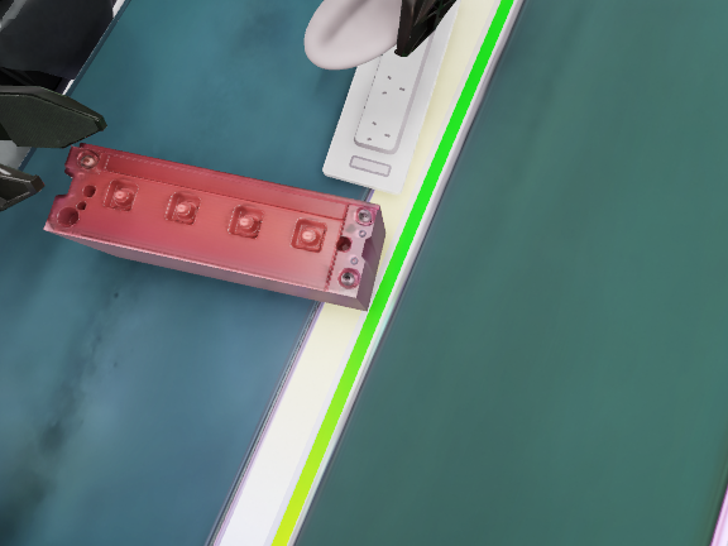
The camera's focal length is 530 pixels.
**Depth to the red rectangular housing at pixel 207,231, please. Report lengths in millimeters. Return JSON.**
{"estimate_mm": 294}

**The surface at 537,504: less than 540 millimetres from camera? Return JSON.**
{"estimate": true}

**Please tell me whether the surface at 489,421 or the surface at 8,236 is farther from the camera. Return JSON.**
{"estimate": "surface at 8,236"}

